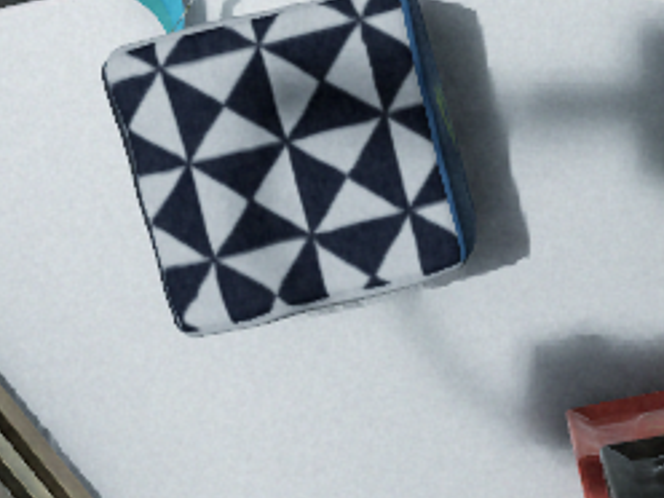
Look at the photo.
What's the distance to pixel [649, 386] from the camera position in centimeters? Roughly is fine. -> Approx. 42 centimetres.
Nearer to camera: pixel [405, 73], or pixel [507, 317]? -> Pixel [405, 73].
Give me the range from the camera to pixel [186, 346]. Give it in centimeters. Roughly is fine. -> Approx. 44 centimetres.
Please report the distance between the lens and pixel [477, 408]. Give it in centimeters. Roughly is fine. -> Approx. 43 centimetres.
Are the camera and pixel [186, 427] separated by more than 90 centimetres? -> No.
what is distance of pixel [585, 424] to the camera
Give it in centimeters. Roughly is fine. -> Approx. 41 centimetres.
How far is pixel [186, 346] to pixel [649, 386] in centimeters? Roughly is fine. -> Approx. 15 centimetres.
